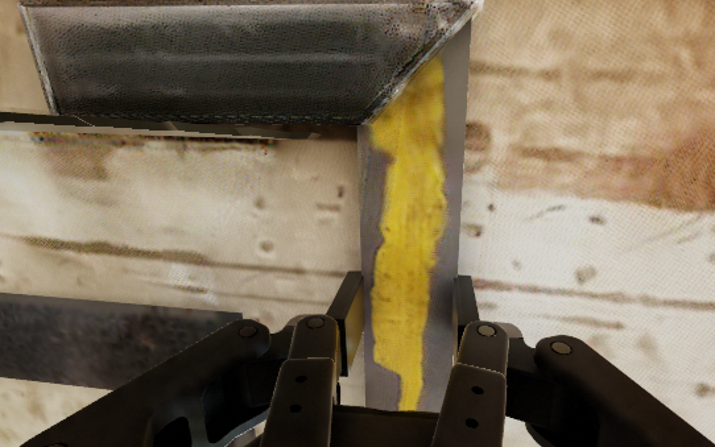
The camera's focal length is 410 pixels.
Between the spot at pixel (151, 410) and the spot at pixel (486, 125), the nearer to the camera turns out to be the spot at pixel (151, 410).
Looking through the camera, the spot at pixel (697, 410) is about 16.1 cm away.
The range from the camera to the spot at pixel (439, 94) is 13.1 cm.
